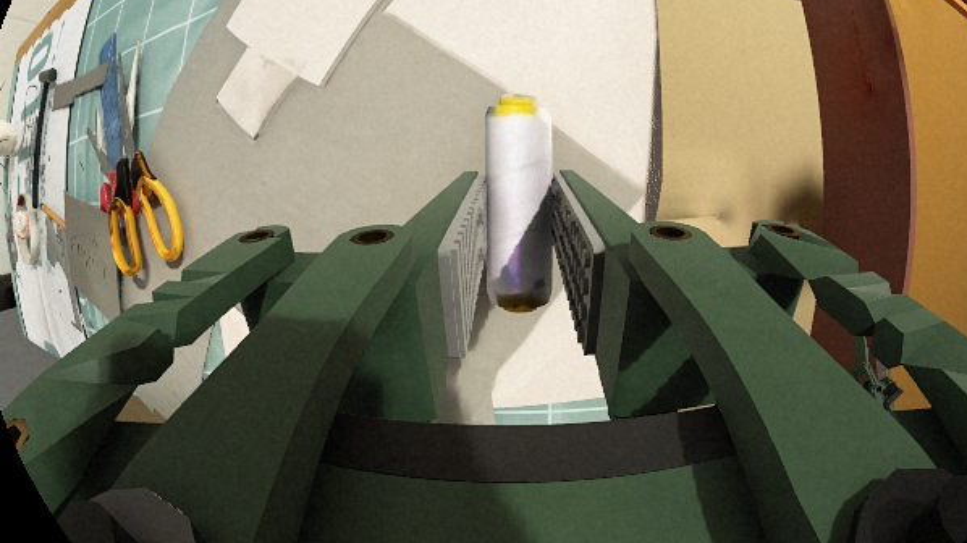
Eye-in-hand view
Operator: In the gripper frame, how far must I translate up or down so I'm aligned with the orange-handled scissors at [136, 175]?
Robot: Up 1.4 centimetres.
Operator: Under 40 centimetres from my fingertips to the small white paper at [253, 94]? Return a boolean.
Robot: True
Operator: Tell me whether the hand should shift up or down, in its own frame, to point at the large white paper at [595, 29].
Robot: Up.
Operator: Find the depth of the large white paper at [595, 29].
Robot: 17.0 centimetres.
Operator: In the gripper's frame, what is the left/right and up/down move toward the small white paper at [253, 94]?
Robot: Left 14.9 centimetres, up 5.0 centimetres.
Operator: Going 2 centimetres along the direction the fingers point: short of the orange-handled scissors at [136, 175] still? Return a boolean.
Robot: True
